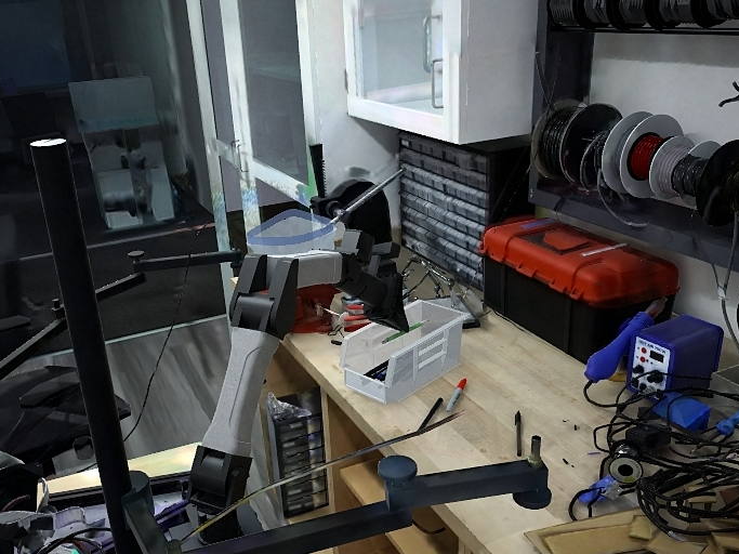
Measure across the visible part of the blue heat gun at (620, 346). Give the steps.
True span ≈ 23.5 cm
Endpoints: (588, 379), (665, 302)
Apparent span = sqrt((665 - 588)^2 + (379 - 302)^2) = 109 px
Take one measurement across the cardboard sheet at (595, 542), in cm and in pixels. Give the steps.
True span ≈ 12.5 cm
Endpoints: (549, 550), (632, 537)
Apparent span = sqrt((632 - 549)^2 + (550 - 537)^2) = 84 px
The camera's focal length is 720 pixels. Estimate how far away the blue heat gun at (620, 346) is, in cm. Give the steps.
Distance = focal length * true span / apparent span = 720 * 23.5 / 109 = 155.2 cm
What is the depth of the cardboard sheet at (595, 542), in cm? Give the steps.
Distance = focal length * true span / apparent span = 720 * 12.5 / 84 = 107.1 cm
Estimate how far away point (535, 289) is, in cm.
172.0
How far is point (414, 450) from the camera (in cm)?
135.3
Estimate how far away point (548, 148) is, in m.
1.690
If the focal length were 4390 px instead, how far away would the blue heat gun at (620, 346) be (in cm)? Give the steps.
Distance = focal length * true span / apparent span = 4390 * 23.5 / 109 = 946.5 cm
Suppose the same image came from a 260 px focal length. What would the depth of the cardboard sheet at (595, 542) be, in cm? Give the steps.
Distance = focal length * true span / apparent span = 260 * 12.5 / 84 = 38.7 cm
